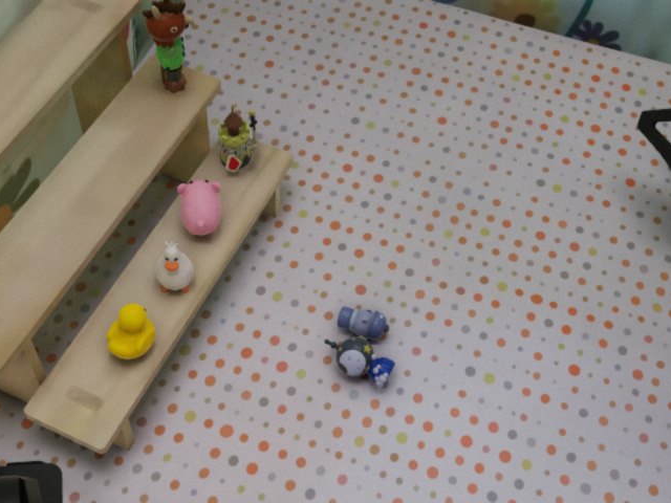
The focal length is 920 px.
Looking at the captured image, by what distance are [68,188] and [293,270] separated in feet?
0.658

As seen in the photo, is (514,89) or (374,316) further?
(514,89)

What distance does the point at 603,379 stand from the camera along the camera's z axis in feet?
2.398

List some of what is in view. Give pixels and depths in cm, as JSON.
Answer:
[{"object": "small white chick figurine", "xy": [175, 269], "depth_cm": 67.3}, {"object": "small blue gray figurine", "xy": [355, 320], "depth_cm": 73.1}, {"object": "pink pig figurine", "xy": [200, 199], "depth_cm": 70.8}, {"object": "round toy figurine", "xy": [362, 358], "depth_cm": 70.0}, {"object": "yellow duck figurine", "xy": [124, 340], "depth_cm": 64.9}, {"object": "castle tower figurine", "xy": [237, 137], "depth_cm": 74.4}]

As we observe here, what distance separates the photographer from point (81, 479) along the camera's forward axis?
26.06 inches

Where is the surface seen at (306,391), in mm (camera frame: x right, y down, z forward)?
(-22, 108, 712)

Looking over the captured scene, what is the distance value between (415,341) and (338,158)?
202 mm

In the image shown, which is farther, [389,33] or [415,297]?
[389,33]

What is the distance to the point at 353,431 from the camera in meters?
0.695

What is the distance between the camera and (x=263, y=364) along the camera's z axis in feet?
2.375

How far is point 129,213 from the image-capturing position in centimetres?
80.4

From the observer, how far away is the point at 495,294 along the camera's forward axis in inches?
30.42

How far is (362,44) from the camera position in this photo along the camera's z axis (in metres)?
0.943

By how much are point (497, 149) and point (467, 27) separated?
0.170 m

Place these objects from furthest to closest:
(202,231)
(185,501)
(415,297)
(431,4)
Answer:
(431,4)
(415,297)
(202,231)
(185,501)

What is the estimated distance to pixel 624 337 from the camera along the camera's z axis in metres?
0.754

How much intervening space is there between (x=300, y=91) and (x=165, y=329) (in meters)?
0.321

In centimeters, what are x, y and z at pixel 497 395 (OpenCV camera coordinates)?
(12.6, 11.2, 71.8)
